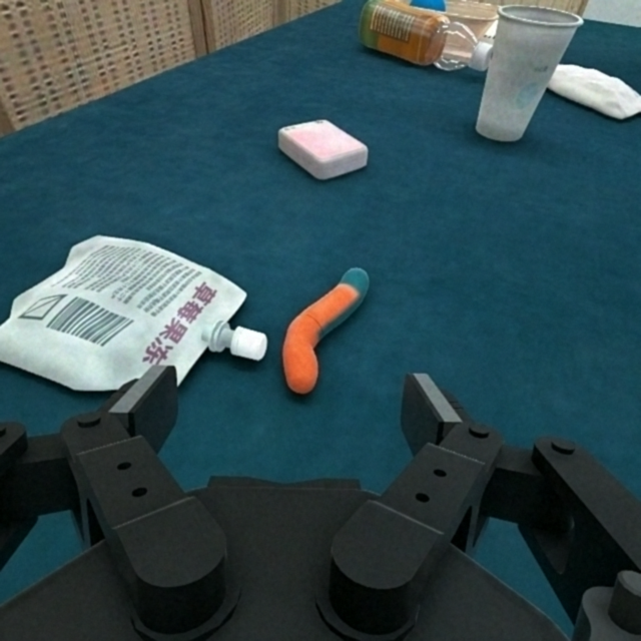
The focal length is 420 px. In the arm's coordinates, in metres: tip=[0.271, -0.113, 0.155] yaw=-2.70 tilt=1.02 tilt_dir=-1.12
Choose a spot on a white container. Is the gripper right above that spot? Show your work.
White container: pixel (538, 31)
Spot straight below the gripper: (291, 460)
Error right in the image ≈ 0.202 m
Error up in the image ≈ 0.355 m
Image right, in the arm's axes = (cos(yaw), sin(yaw)) = (cos(-2.70), sin(-2.70)) = (-0.904, -0.427)
Image up, in the arm's axes = (-sin(yaw), cos(yaw)) = (0.427, -0.904)
Move = error right · image right + error up · image up = 0.202 · (-0.904, -0.427) + 0.355 · (0.427, -0.904) = (-0.031, -0.407) m
Target = tip + move = (0.271, -0.113) + (-0.031, -0.407) = (0.240, -0.520) m
Length of the move = √((-0.031)² + (-0.407)²) = 0.408 m
Lined up (within 0.02 m)? 0.408 ≥ 0.02, so no
